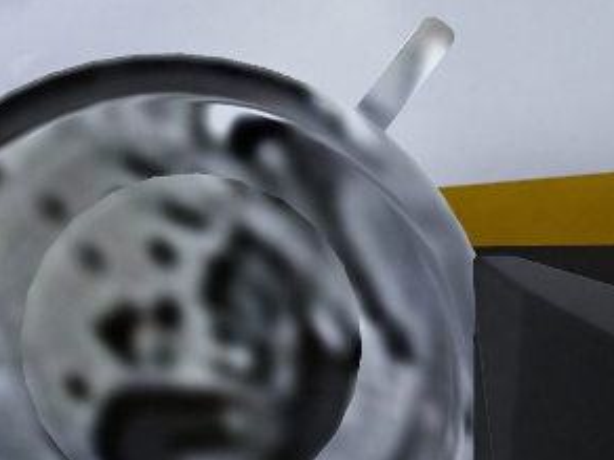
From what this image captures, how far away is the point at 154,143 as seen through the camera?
82 mm

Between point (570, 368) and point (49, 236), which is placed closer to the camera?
point (570, 368)

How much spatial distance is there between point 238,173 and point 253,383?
12mm

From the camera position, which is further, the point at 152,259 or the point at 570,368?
the point at 152,259

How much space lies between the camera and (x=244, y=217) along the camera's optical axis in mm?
79

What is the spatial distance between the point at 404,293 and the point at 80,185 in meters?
0.019

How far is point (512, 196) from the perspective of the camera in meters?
0.151

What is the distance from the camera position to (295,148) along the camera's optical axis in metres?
0.082

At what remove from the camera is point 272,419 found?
0.260ft

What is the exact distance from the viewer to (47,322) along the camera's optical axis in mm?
79

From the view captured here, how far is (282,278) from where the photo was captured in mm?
79

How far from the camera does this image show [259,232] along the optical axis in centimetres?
7.9

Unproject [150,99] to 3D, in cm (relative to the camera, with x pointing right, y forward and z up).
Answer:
(-0.9, 8.1, 0.7)

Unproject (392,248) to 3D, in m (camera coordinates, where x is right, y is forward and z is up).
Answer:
(0.005, 0.083, -0.001)

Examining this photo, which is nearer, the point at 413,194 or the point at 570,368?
the point at 570,368

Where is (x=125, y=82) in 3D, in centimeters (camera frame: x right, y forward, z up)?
(-1.0, 7.7, 0.8)

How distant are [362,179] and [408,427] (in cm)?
1.4

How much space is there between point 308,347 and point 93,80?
0.018 metres

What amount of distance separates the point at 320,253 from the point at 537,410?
0.021m

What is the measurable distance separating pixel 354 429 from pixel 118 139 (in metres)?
0.021

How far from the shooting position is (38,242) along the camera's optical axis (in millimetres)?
82
